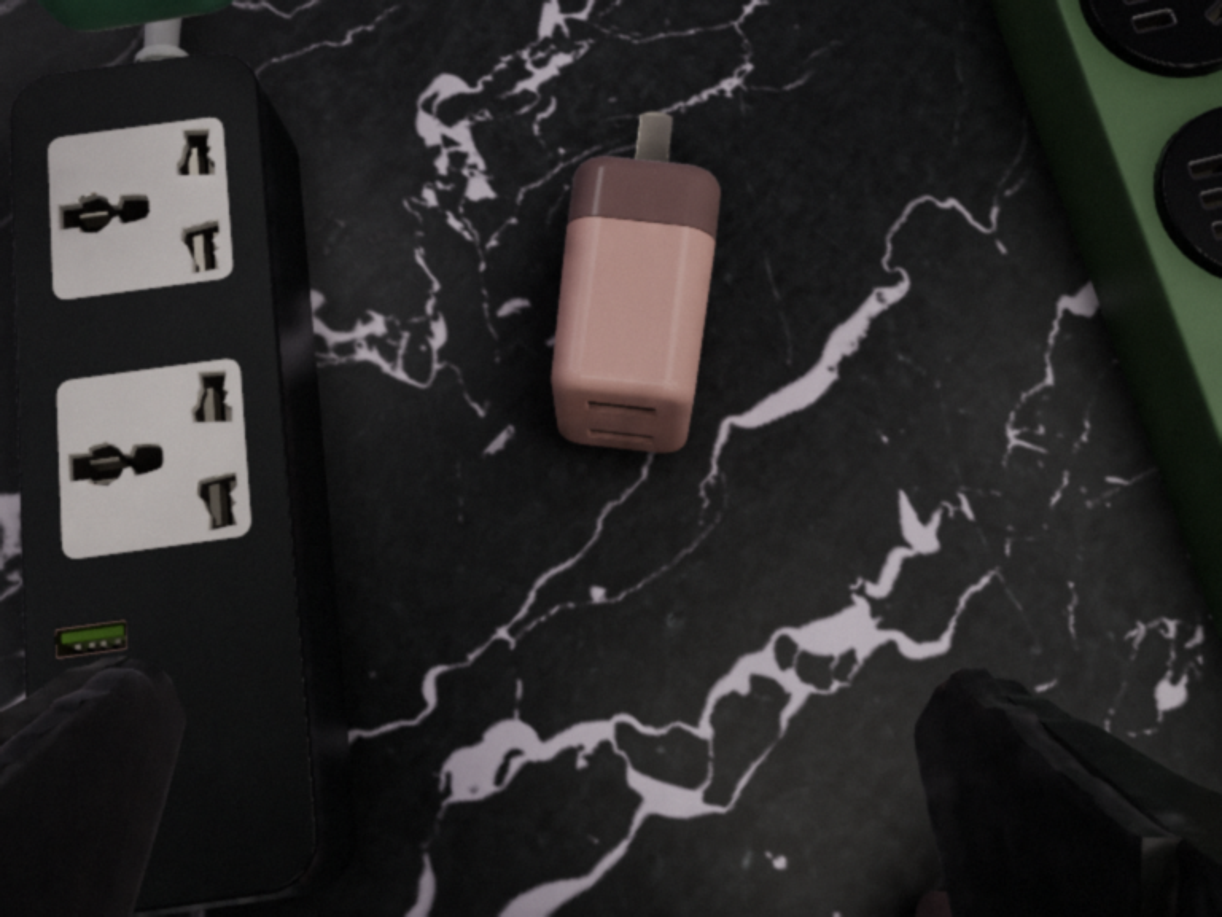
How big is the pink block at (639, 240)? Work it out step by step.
Physical size: about 6.5 cm
Opposite edges: (617, 448), (654, 111)
Apparent size = sqrt((654 - 617)^2 + (448 - 111)^2) = 339 px
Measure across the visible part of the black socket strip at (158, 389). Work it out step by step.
Physical size: about 15.7 cm
Opposite edges: (131, 64), (203, 908)
Apparent size = sqrt((203 - 131)^2 + (908 - 64)^2) = 847 px
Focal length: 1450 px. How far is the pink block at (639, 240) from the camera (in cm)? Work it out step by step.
Distance = focal length * physical size / apparent size = 1450 * 6.5 / 339 = 27.8 cm
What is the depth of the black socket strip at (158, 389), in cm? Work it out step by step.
Distance = focal length * physical size / apparent size = 1450 * 15.7 / 847 = 26.9 cm
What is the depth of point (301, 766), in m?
0.24
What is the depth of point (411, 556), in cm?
28.6
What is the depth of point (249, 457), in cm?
25.9
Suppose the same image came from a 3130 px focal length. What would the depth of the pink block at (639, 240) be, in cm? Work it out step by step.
Distance = focal length * physical size / apparent size = 3130 * 6.5 / 339 = 60.0 cm
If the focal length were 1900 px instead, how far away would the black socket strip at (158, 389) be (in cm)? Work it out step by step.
Distance = focal length * physical size / apparent size = 1900 * 15.7 / 847 = 35.2 cm
